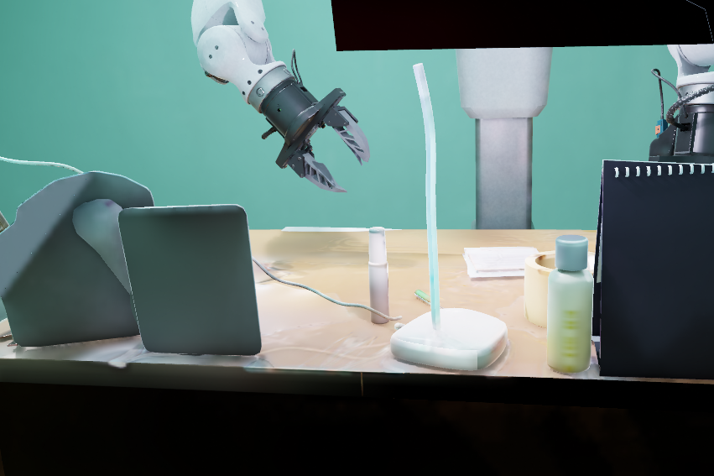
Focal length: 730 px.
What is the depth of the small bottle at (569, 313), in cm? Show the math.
True size ≈ 9.6 cm
Edges: (568, 373), (571, 271)
Size in the image = √((571 − 568)² + (373 − 271)²) = 102 px
Depth = focal length × true size ÷ size in the image = 730 × 9.6 ÷ 102 = 68.7 cm
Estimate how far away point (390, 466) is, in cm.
76.5
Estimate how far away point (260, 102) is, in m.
1.05
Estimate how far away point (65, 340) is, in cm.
79.9
